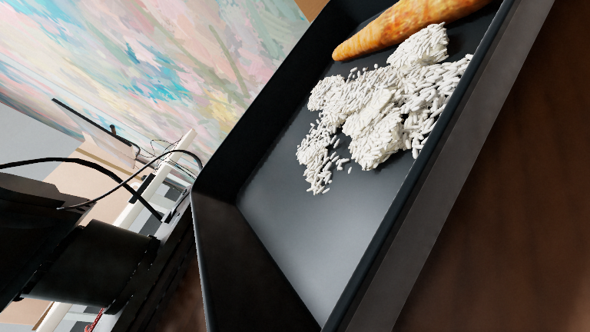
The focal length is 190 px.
The distance from the camera to the spot at [326, 34] is 23 centimeters.
In this photo, of the spot at [293, 330] and the spot at [1, 310], the one closer to the camera is the spot at [293, 330].
Of the spot at [411, 97] and the spot at [111, 282], the more remote from the camera is the spot at [111, 282].
The range from the camera to the spot at [366, 60] is 17 centimeters.
The spot at [85, 295] sits 15 centimeters from the camera.
